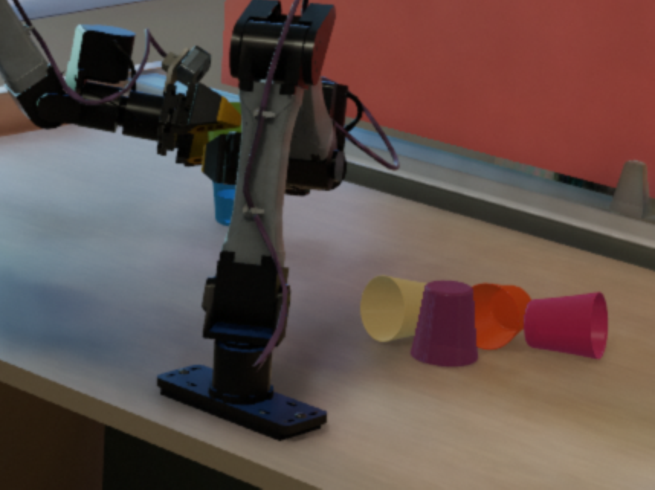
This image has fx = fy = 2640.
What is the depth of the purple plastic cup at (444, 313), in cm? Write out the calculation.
True size ≈ 10.0 cm
Opposite edges: (444, 281), (444, 366)
Size in pixels = 366 − 281 = 85 px
Depth = focal length × true size ÷ size in pixels = 2640 × 10.0 ÷ 85 = 310.6 cm
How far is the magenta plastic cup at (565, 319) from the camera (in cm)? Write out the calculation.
True size ≈ 6.4 cm
Opposite edges: (565, 296), (565, 352)
Size in pixels = 352 − 296 = 56 px
Depth = focal length × true size ÷ size in pixels = 2640 × 6.4 ÷ 56 = 301.7 cm
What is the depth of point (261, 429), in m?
2.77
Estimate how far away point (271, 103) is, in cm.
281.1
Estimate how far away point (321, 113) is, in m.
2.99
